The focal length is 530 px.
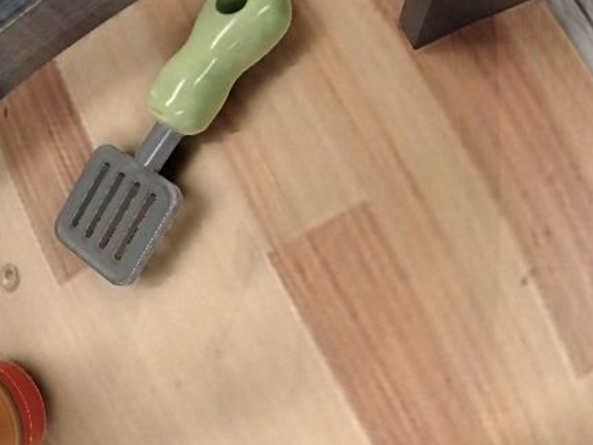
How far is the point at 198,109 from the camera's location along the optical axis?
13.1 cm

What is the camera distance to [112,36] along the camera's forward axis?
5.98 inches

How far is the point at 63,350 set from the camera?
146 mm

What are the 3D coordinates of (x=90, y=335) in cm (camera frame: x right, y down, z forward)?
(-6.1, 3.2, 14.6)

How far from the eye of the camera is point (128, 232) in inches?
5.36

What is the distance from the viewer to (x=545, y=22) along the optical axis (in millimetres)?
139

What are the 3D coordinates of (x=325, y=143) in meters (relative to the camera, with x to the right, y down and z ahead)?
(0.008, -0.021, 0.143)

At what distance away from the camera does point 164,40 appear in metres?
0.150

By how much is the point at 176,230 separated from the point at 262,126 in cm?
3.7

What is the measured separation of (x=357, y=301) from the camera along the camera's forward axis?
13.9cm

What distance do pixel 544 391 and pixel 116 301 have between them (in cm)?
12.5

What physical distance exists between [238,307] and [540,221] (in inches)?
3.41

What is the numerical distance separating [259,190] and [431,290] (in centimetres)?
5.4

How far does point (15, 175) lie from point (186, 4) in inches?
2.94

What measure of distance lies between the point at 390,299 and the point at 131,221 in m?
0.072

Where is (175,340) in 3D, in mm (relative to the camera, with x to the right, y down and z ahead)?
(-34, 33, 143)

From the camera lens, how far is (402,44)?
0.143m

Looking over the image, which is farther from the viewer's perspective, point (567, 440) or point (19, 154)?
point (19, 154)

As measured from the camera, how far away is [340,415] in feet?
0.449
